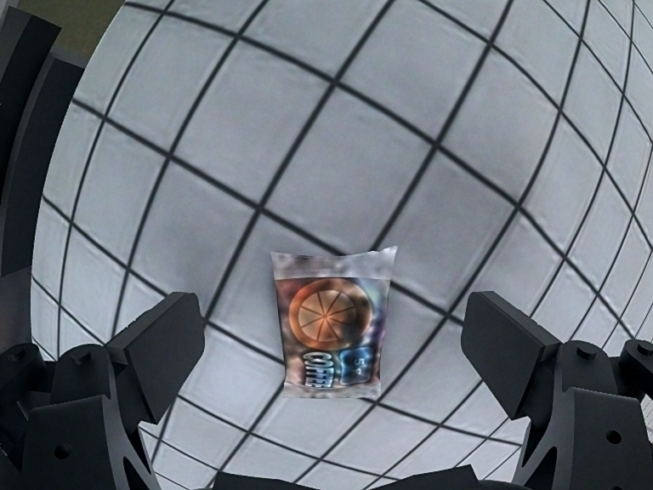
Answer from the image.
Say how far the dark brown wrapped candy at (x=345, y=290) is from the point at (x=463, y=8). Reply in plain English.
Somewhere around 4.5 inches.

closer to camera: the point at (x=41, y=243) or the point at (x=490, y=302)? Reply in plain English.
That's the point at (x=490, y=302).

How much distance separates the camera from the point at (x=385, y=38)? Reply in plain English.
3.1 inches.

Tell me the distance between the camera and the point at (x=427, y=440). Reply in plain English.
The depth is 4.5 inches.

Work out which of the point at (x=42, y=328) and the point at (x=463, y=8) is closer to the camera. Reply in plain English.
Closer: the point at (x=463, y=8)

